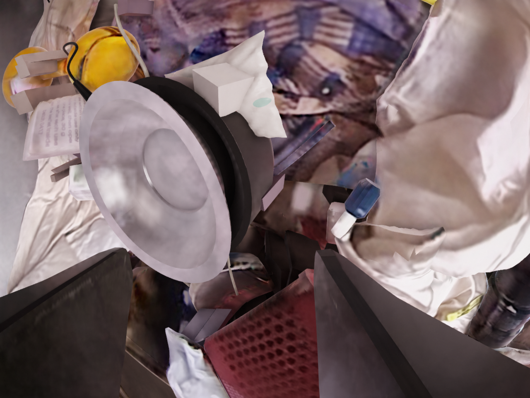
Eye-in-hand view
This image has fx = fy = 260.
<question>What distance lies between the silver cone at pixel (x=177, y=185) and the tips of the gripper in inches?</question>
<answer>approximately 5.3 inches</answer>
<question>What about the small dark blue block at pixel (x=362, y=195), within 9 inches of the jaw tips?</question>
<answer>yes</answer>
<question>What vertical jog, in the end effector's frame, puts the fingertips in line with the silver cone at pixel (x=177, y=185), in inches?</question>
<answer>0.7 inches up</answer>
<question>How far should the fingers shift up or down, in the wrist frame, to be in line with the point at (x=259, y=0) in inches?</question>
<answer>5.9 inches up</answer>
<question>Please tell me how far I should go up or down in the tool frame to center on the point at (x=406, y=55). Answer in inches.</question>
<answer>4.0 inches up</answer>
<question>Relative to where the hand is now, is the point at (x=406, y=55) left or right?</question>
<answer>right</answer>
